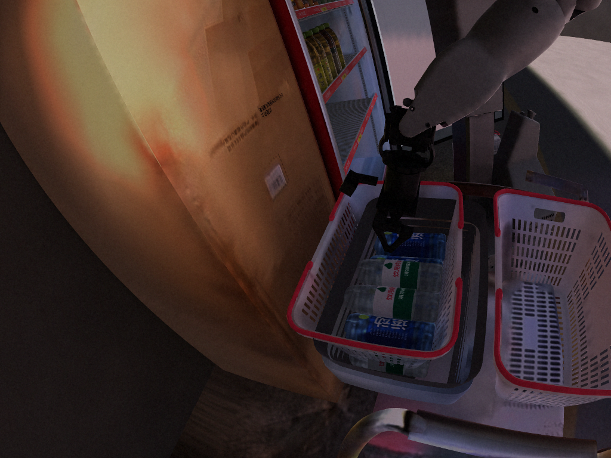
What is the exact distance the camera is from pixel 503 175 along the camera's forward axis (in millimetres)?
986

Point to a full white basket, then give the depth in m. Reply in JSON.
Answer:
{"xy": [293, 312], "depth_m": 0.531}

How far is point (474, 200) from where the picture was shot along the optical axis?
3.404 feet

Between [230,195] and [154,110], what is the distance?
19.2 centimetres

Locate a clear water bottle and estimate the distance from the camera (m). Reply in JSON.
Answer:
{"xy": [413, 299], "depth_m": 0.527}

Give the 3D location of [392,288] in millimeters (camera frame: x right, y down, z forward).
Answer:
(170, 117, 561)

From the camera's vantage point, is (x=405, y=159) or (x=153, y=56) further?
(x=405, y=159)

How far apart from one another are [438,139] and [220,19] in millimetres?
1589

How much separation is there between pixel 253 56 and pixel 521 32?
462mm

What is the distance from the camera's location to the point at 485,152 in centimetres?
90.6

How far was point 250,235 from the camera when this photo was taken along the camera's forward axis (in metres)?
0.535

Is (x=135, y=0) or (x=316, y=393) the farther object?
(x=316, y=393)

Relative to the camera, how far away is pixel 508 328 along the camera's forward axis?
0.555 metres

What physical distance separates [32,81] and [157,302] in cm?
67.6

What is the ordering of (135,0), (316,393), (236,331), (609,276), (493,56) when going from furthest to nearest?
1. (316,393)
2. (236,331)
3. (609,276)
4. (493,56)
5. (135,0)

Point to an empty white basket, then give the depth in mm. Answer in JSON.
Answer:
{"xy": [582, 218], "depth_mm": 482}

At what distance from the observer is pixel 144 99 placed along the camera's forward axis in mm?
314

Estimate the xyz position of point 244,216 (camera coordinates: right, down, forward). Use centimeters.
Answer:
(-10.7, -2.2, 51.6)

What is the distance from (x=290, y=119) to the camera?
644mm

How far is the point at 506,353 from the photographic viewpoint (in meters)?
0.517
